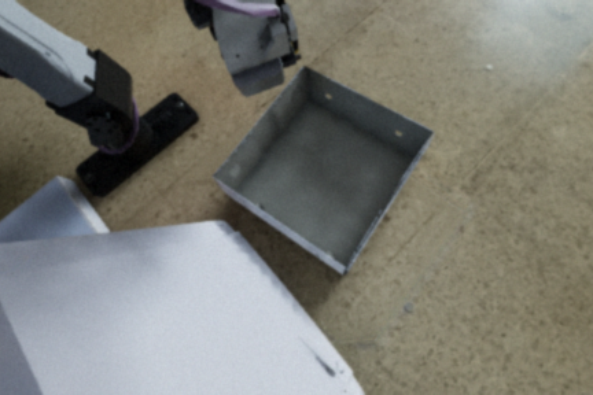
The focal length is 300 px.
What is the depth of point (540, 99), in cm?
45.9
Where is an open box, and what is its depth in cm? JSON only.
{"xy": [305, 174], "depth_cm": 44.8}
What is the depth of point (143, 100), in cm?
51.9
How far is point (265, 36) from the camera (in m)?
0.233
